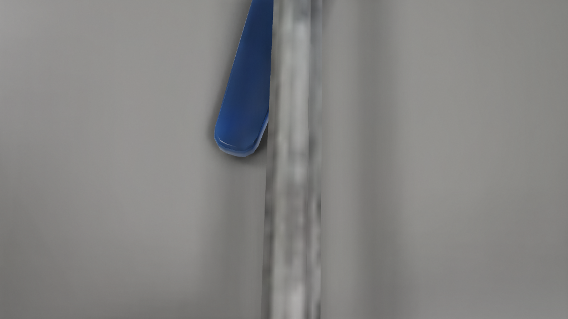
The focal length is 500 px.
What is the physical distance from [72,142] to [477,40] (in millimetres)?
126

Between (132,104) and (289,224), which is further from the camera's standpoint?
(132,104)

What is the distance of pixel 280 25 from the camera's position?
0.392 feet

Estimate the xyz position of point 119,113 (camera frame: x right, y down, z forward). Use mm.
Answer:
(-49, -14, 150)

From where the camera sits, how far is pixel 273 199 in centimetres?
11.0

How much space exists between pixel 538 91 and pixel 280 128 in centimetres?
8.7

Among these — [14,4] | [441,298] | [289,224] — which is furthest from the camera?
[14,4]

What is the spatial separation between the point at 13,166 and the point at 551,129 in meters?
0.16

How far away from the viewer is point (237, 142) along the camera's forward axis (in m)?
0.14

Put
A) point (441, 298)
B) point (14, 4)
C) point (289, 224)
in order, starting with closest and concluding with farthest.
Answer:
point (289, 224) < point (441, 298) < point (14, 4)

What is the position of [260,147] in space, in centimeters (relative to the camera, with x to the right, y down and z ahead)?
(-0.7, -0.4, 14.7)

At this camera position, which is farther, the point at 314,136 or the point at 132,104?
the point at 132,104

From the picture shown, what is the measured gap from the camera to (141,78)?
152mm

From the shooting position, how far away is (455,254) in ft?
0.46

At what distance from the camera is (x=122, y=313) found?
0.447ft

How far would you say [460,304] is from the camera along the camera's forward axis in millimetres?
136

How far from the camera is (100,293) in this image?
0.451ft

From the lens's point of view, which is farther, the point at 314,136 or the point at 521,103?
the point at 521,103

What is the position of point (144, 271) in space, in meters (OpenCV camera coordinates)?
(-0.039, 0.031, 0.139)

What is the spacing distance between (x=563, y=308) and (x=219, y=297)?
9.3 centimetres

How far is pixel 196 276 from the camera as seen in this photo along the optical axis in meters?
0.14

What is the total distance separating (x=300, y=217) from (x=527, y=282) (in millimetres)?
73

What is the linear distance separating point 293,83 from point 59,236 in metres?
0.08
